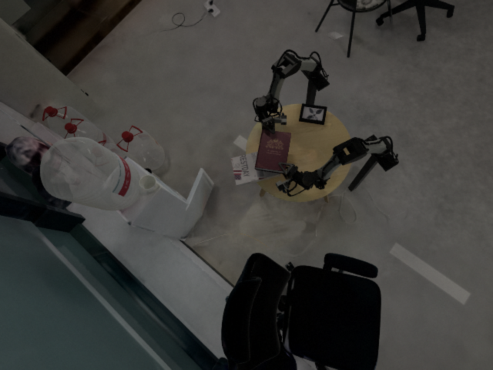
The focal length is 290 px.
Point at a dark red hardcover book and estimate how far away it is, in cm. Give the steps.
Location: (270, 149)
Edges: (258, 148), (287, 153)
Apparent size = sqrt((287 - 258)^2 + (153 - 148)^2) = 29 px
Real size: about 16.2 cm
Distance from the camera = focal length * real size / apparent size = 290 * 16.2 / 29 = 162.0 cm
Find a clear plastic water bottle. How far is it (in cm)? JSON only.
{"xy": [129, 145], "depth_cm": 218.5}
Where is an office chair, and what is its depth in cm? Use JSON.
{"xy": [344, 320], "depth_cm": 161.7}
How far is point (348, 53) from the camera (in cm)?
260.5
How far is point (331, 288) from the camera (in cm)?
167.4
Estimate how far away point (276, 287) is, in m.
1.50
